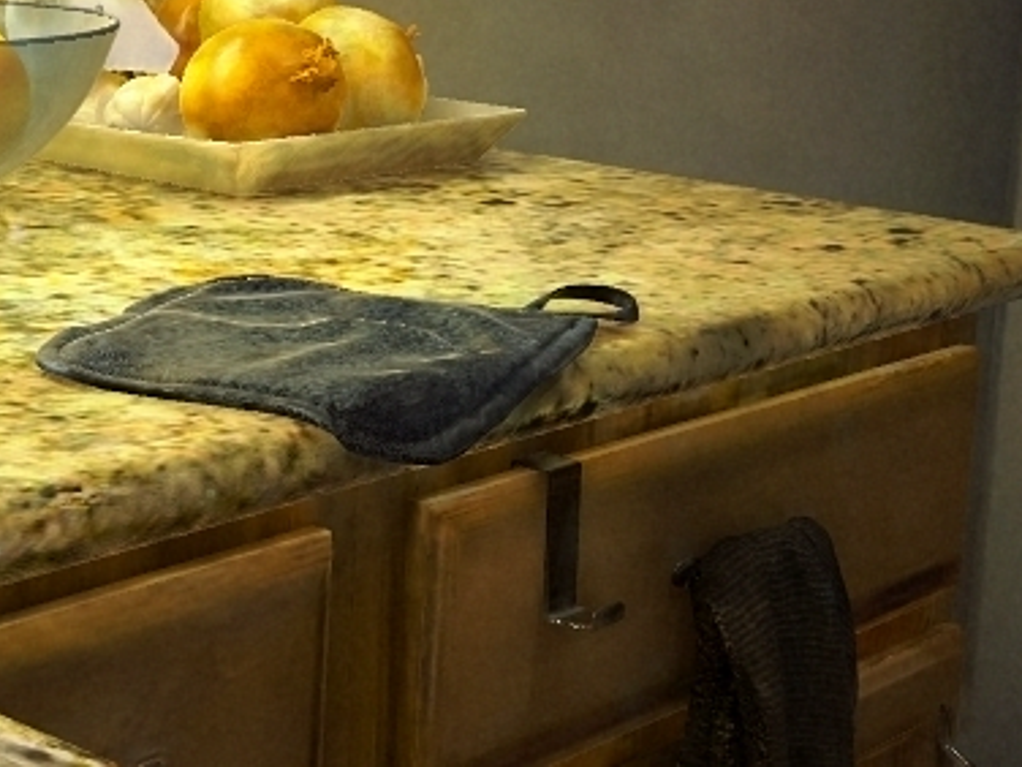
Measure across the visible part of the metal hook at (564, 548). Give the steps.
Actual size ~ 8.2 cm
Opposite edges: (535, 454), (591, 633)
Size in the image = sqrt((591 - 535)**2 + (633 - 454)**2) = 188 px
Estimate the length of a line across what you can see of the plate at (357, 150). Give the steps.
Actual size ~ 28.1 cm
Opposite edges: (68, 164), (505, 134)
Size in the image = sqrt((505 - 68)**2 + (164 - 134)**2) = 438 px
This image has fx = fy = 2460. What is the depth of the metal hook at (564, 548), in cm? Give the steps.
Depth = focal length * actual size / size in the image = 2460 * 8.2 / 188 = 107.3 cm
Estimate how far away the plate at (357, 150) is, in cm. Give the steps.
Depth = focal length * actual size / size in the image = 2460 * 28.1 / 438 = 157.8 cm
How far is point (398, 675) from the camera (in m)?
1.039
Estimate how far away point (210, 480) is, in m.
0.877
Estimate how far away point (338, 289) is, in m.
1.134
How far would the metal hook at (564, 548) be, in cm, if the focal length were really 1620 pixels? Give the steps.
Depth = focal length * actual size / size in the image = 1620 * 8.2 / 188 = 70.7 cm
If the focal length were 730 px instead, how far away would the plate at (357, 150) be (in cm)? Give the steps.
Depth = focal length * actual size / size in the image = 730 * 28.1 / 438 = 46.8 cm
